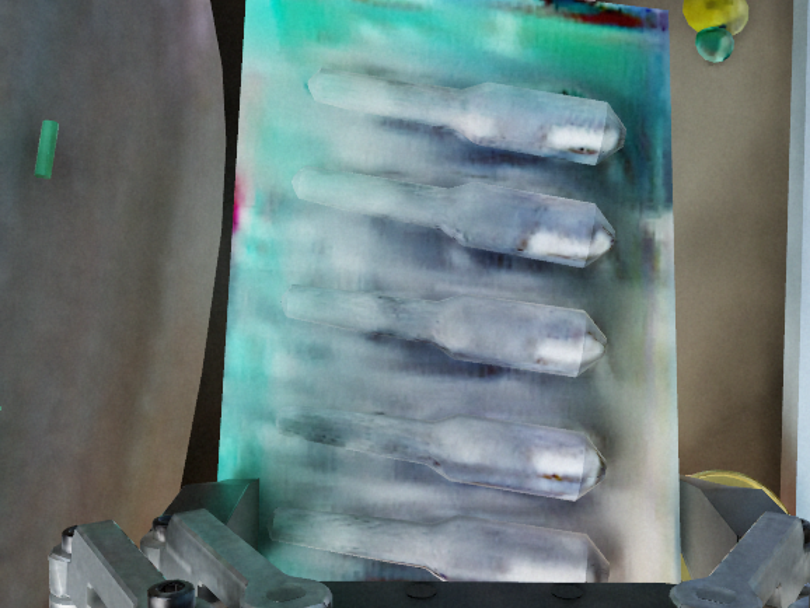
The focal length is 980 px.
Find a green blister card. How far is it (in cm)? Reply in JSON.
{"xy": [513, 301], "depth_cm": 20.2}
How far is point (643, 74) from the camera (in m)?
0.215
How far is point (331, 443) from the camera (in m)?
0.200
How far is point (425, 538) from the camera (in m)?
0.196
